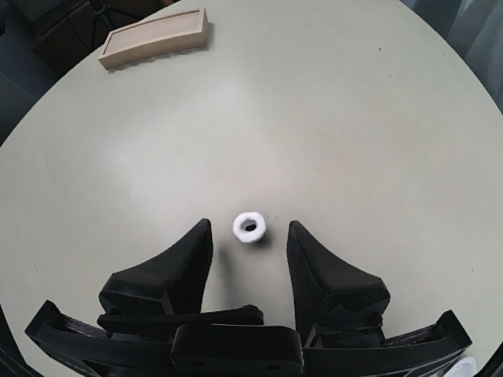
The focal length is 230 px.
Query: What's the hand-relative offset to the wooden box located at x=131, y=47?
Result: Left 114 mm, up 130 mm and forward 95 mm
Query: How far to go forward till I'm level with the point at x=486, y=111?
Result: Approximately 87 mm
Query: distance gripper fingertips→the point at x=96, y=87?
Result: Approximately 211 mm
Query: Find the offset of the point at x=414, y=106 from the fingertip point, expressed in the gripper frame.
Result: Right 149 mm, up 78 mm and forward 76 mm
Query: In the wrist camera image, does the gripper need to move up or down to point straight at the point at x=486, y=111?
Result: Up
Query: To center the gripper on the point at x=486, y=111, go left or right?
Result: Right
